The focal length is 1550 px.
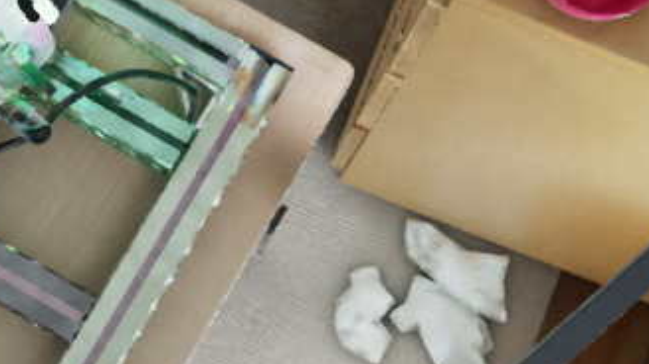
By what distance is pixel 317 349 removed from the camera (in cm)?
195.5

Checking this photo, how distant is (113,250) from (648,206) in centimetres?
66.2

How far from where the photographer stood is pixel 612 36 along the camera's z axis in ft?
4.137

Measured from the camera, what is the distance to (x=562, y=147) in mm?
1534

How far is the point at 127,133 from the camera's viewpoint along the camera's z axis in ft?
3.805

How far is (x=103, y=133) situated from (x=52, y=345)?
0.164 meters

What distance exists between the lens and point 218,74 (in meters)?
1.177

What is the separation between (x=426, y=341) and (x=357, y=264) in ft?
0.437

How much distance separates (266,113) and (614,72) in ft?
1.020

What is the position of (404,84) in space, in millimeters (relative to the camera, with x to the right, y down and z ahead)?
(79, -96, 1527)

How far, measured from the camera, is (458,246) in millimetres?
1979

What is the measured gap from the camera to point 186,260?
1.186m

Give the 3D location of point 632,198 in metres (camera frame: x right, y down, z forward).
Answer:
(0.319, 0.018, 1.611)

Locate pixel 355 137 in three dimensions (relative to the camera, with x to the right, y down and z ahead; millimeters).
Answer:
(35, -50, 1764)

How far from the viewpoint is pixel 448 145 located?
5.479ft

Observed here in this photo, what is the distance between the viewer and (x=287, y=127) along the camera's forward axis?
1.212 m
